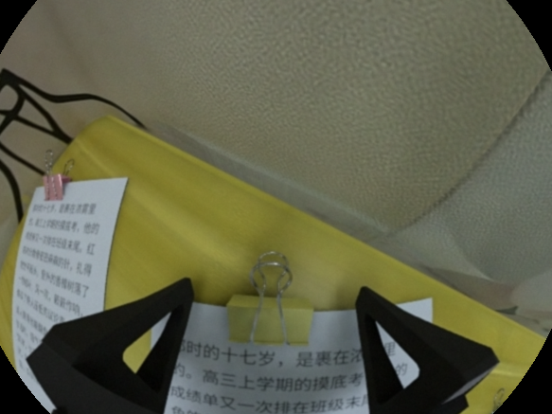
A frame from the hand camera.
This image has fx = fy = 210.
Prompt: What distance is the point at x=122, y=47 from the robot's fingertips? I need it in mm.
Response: 185

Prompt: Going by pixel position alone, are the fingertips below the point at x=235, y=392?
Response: no

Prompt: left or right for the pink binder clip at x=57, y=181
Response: left

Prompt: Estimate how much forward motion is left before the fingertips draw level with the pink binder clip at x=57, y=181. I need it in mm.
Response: 62

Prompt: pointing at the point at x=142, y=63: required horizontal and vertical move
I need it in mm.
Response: left: 88, up: 131

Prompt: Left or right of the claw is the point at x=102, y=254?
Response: left

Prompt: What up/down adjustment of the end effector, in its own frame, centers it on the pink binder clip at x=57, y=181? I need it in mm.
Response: up: 48

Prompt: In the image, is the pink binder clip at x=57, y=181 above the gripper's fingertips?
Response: yes

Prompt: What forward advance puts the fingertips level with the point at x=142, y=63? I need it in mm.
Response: 41

